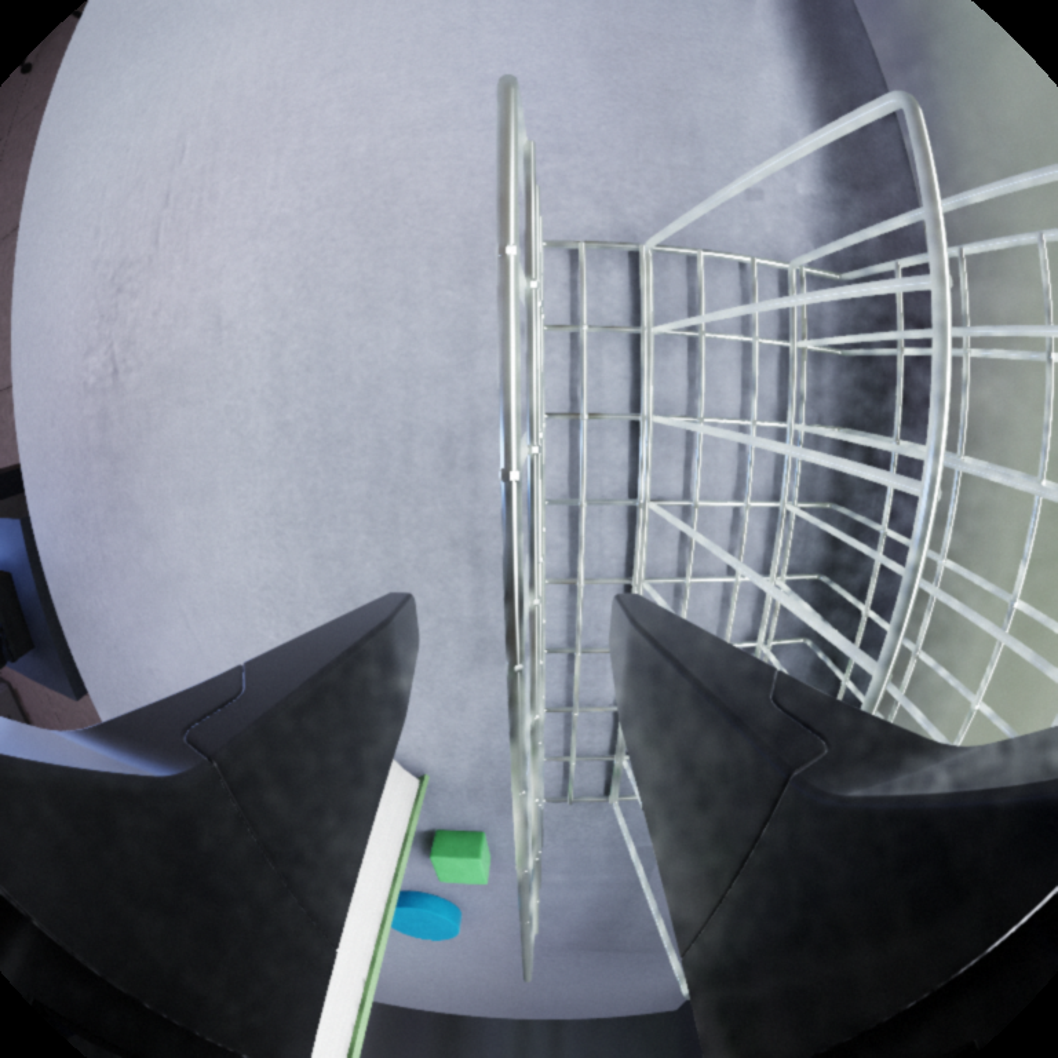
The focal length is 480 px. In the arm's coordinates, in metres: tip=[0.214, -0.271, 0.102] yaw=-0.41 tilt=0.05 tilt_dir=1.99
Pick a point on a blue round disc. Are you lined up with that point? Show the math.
Blue round disc: at (433, 916)
Where the gripper would land: (530, 502)
Error right in the image ~ -0.061 m
Error up in the image ~ -0.264 m
Image right, in the arm's axes = (cos(yaw), sin(yaw)) = (cos(-0.41), sin(-0.41)) = (0.917, -0.399)
Image up, in the arm's axes = (-sin(yaw), cos(yaw)) = (0.399, 0.917)
Move = error right * image right + error up * image up = -0.061 * (0.917, -0.399) + (-0.264) * (0.399, 0.917) = (-0.161, -0.218) m
New position = tip + move = (0.214, -0.271) + (-0.161, -0.218) = (0.053, -0.489) m
Distance to move = sqrt((-0.161)**2 + (-0.218)**2) = 0.271 m
Lined up (within 0.02 m)? 0.271 >= 0.02, so no
